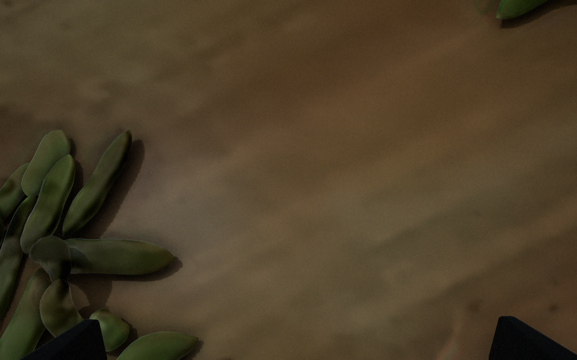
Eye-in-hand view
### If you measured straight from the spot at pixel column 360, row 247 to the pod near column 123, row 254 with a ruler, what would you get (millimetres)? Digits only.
84

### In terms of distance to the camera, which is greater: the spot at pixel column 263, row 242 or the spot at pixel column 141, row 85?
spot at pixel column 141, row 85

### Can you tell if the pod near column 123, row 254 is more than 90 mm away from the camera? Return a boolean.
true

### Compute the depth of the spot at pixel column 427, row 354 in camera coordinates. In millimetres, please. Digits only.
150

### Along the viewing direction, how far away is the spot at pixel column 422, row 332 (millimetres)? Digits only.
153

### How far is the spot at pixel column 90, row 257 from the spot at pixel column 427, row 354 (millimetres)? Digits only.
120

